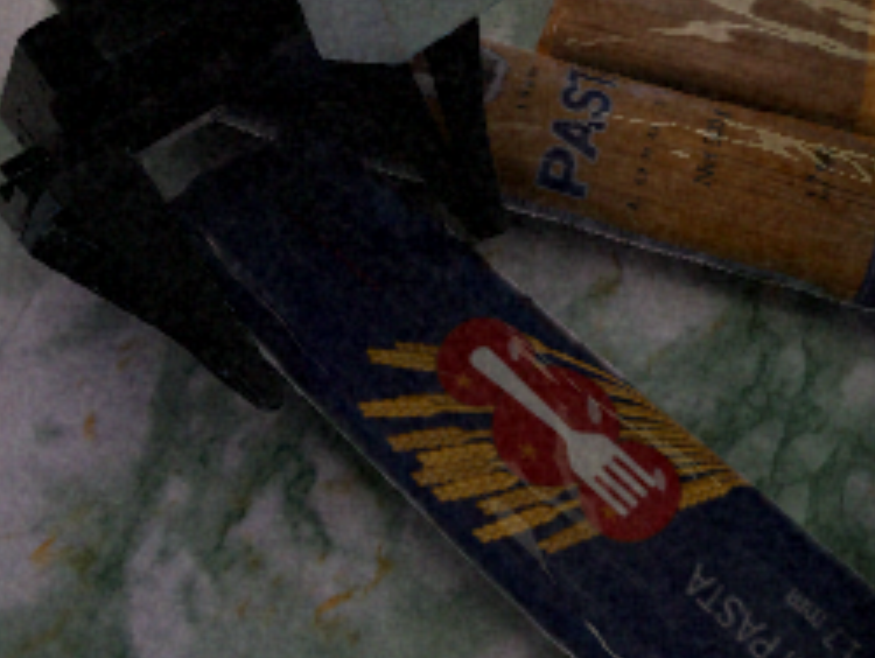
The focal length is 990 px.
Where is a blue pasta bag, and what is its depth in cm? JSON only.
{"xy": [414, 386], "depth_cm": 26.6}
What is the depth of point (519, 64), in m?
0.335
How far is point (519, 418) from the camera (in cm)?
26.3
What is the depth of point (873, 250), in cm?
32.4
